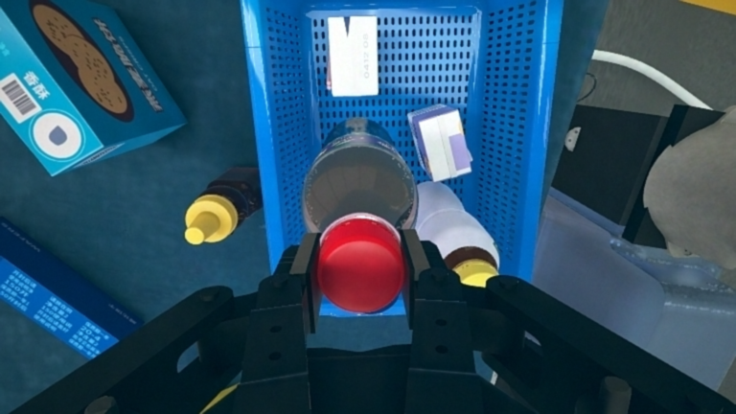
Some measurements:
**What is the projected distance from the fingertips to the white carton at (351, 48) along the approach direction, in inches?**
8.7 inches

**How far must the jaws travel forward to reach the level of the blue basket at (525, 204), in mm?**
226 millimetres

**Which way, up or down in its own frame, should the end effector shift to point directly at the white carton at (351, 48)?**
up

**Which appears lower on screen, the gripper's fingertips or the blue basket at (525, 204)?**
the gripper's fingertips

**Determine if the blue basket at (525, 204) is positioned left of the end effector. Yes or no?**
no

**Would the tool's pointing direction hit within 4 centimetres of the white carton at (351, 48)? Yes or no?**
no

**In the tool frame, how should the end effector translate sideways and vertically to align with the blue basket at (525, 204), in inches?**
right by 6.3 inches, down by 2.1 inches

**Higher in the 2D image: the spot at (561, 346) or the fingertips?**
the fingertips

